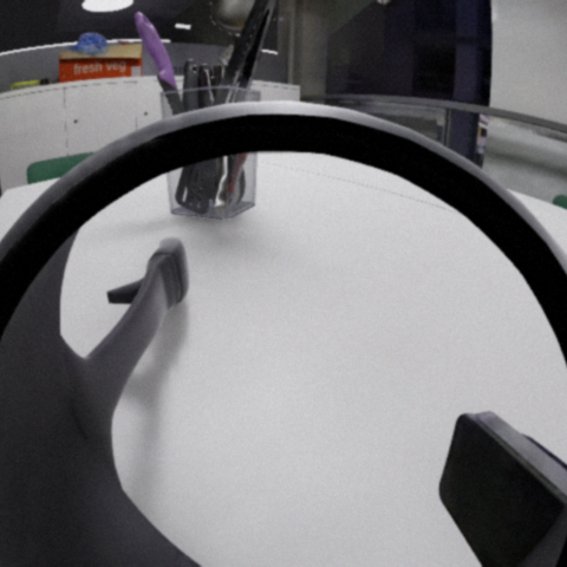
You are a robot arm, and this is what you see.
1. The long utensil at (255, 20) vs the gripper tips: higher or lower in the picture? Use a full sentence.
The long utensil at (255, 20) is higher in the picture.
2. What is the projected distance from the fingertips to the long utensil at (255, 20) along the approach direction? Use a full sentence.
The fingertips would draw even with the long utensil at (255, 20) after a forward move of 26.3 centimetres.
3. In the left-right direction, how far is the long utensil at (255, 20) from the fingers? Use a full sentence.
The lateral move that lines the hand up with the long utensil at (255, 20) is 1.3 centimetres to the left.
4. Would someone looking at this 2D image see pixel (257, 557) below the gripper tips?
Yes.
